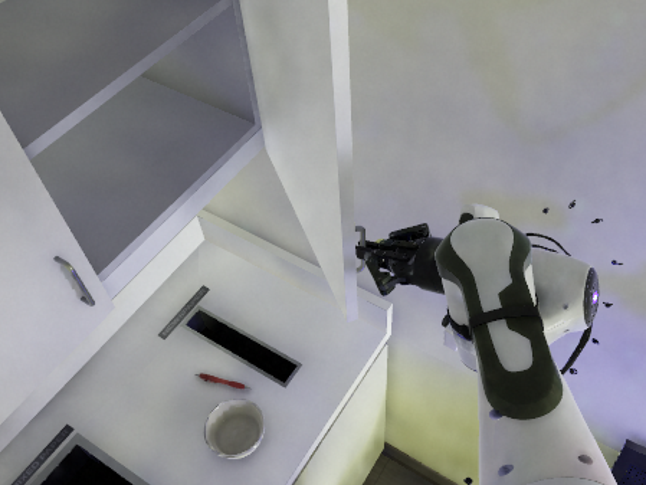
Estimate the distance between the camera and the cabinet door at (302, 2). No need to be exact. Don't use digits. Twenty-six inches
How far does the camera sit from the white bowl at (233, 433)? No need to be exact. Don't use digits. Fifty-five inches
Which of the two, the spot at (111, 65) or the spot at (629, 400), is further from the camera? The spot at (629, 400)
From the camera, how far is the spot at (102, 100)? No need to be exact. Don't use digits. Thirty-five inches
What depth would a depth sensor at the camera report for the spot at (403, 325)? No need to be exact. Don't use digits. Sixty inches
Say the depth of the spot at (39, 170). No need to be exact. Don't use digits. Forty-six inches
